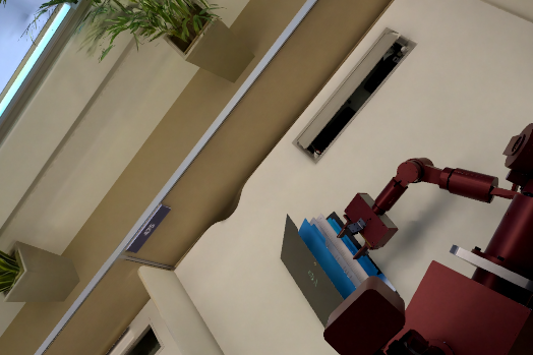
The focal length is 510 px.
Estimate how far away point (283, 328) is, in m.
1.64
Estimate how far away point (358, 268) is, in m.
1.45
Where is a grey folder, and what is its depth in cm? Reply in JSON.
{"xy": [307, 272], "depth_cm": 152.7}
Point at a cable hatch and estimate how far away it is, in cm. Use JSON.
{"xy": [383, 75], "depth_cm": 176.8}
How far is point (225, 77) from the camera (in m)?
3.11
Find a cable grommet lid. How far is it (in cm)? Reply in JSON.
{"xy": [381, 45], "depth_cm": 168.5}
